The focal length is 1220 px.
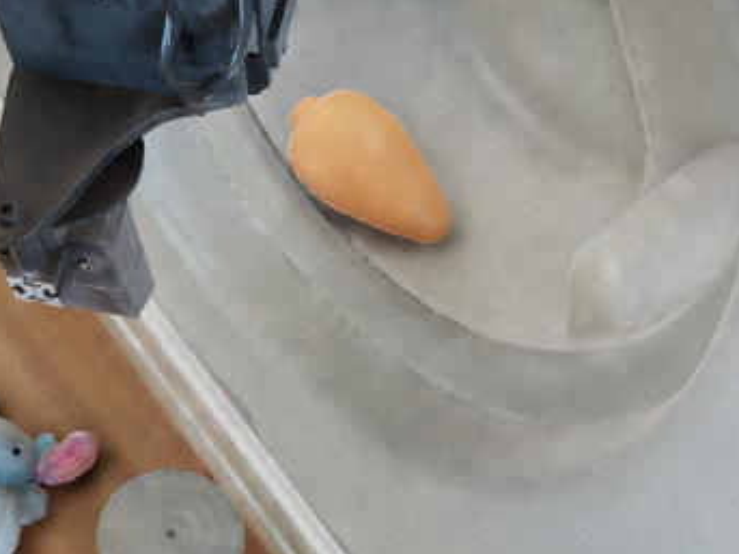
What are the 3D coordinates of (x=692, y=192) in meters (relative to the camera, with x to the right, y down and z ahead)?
(0.081, -0.021, 0.314)

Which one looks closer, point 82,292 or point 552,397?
point 82,292

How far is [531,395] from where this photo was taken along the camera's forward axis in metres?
0.308

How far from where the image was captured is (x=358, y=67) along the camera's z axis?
1.319ft

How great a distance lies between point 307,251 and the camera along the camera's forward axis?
37.5cm

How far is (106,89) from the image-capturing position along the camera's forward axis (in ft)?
0.756

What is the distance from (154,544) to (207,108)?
0.547 feet

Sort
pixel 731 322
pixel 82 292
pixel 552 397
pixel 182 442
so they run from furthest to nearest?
1. pixel 182 442
2. pixel 552 397
3. pixel 82 292
4. pixel 731 322

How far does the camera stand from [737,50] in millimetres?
311

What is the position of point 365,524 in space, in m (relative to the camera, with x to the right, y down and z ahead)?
(-0.001, 0.072, 0.355)

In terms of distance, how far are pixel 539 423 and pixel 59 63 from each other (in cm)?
14.9

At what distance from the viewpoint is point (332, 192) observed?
0.361 m

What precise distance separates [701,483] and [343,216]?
180mm

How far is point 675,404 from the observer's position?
0.739ft

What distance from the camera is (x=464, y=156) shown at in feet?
1.299

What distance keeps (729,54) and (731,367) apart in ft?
0.439

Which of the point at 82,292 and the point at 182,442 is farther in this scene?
the point at 182,442
